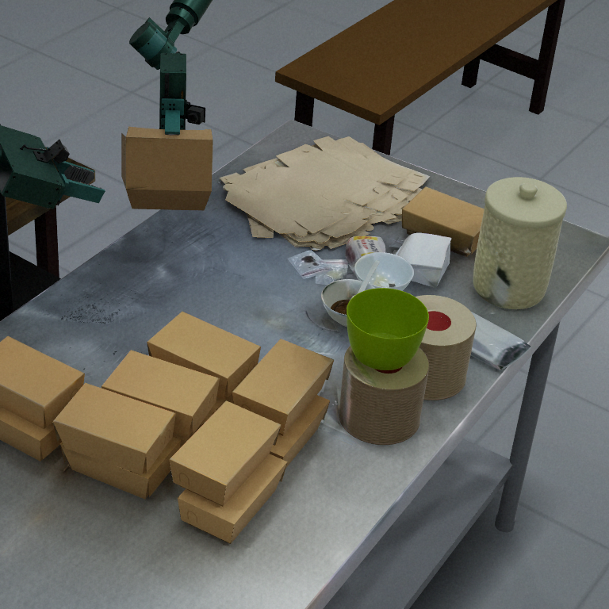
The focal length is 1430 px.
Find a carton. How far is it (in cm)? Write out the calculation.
Position in the image: (230, 465)
Edges: (199, 428), (251, 474)
Apparent size = √((251 - 199)² + (474 - 428)²) = 69 px
Actual size ≈ 9.7 cm
Distance from the camera = focal length · actual size / apparent size = 1430 · 9.7 / 69 = 201.0 cm
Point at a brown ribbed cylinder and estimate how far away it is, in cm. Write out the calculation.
Position in the image: (401, 417)
Edges: (341, 395), (421, 409)
Apparent size = √((421 - 341)² + (409 - 395)²) = 81 px
Actual size ≈ 12.2 cm
Distance from the camera = focal length · actual size / apparent size = 1430 · 12.2 / 81 = 215.4 cm
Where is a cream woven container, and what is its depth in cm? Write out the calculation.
Position in the image: (502, 270)
Edges: (475, 253), (552, 267)
Apparent size = √((552 - 475)² + (267 - 253)²) = 78 px
Actual size ≈ 13.0 cm
Distance from the camera = focal length · actual size / apparent size = 1430 · 13.0 / 78 = 238.3 cm
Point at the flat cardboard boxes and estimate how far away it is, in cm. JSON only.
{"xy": [310, 174], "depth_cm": 270.3}
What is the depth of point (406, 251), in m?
2.481
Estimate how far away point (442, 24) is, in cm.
390.1
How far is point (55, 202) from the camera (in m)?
2.184
